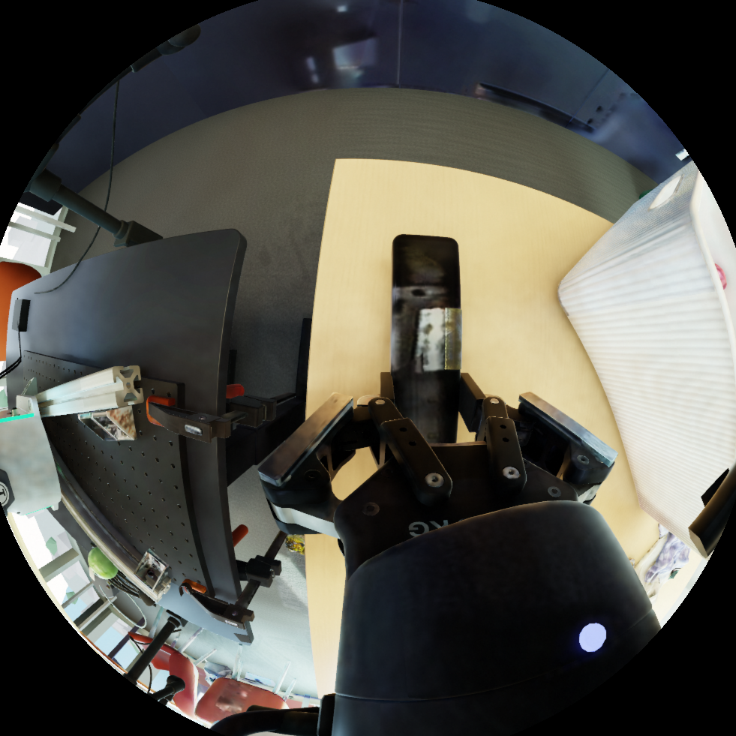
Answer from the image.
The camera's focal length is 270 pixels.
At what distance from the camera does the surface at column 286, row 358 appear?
Approx. 96.0 centimeters.
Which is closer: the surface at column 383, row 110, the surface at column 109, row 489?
The surface at column 109, row 489.
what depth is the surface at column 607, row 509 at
Approx. 20.5 centimeters.
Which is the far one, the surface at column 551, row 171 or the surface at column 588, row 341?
The surface at column 551, row 171.
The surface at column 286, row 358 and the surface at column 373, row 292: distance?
Approx. 81.0 centimeters.
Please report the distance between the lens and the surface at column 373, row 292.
Approx. 21.0 centimeters.
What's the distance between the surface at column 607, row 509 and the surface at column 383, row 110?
Approx. 164.3 centimeters.
